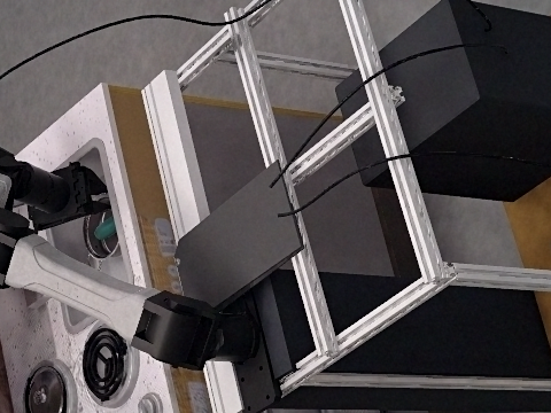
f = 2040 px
| the surface at (301,91) z distance from camera | 3.7 metres |
| the surface at (424,133) z distance from camera | 2.7 metres |
| the surface at (514,135) z distance from camera | 2.8 metres |
| the pot lid near (48,382) z distance from camera | 3.1 metres |
| the surface at (519,357) z distance from camera | 2.9 metres |
